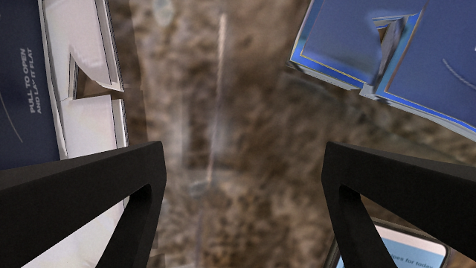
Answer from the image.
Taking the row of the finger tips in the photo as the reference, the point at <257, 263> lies below it.
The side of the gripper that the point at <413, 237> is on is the right.
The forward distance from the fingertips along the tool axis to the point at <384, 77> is 81 millimetres.
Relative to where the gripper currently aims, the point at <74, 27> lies 92 millimetres to the left and 32 millimetres up.
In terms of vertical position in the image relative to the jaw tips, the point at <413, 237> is further down.
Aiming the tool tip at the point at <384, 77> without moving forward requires 82 millimetres to the right and 6 millimetres up.
